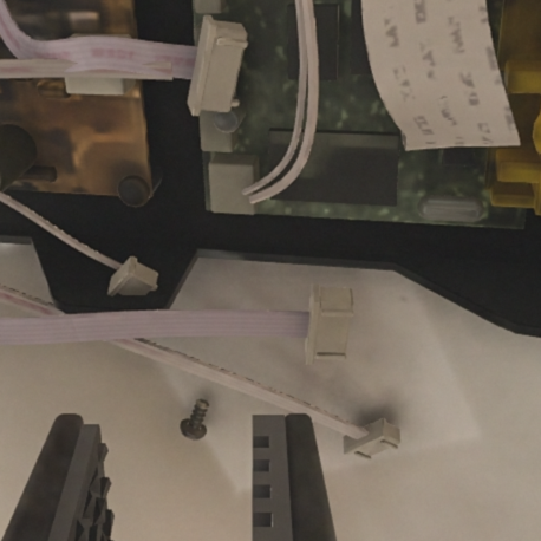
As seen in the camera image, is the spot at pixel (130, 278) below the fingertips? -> no
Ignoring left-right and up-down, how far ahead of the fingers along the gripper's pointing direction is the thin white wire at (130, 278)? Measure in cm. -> 4.0 cm
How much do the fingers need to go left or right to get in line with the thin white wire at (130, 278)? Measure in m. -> 0.012 m left
